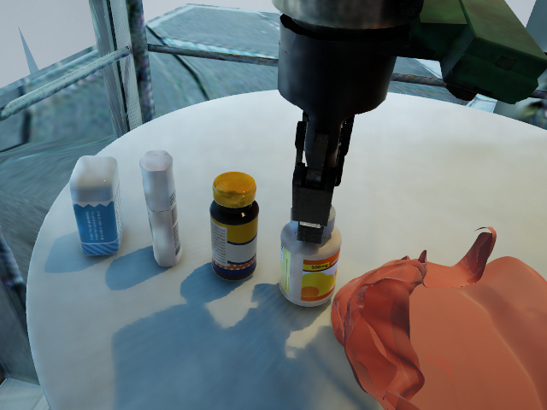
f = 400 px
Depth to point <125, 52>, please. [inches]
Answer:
60
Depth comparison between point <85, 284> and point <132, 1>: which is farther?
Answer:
point <132, 1>
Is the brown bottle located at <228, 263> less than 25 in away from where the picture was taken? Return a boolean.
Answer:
true
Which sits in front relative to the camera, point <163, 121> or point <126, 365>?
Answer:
point <126, 365>
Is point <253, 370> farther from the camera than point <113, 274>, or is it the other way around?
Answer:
point <113, 274>
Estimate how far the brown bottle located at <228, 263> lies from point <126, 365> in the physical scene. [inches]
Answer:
5
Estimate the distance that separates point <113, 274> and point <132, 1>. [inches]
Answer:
53
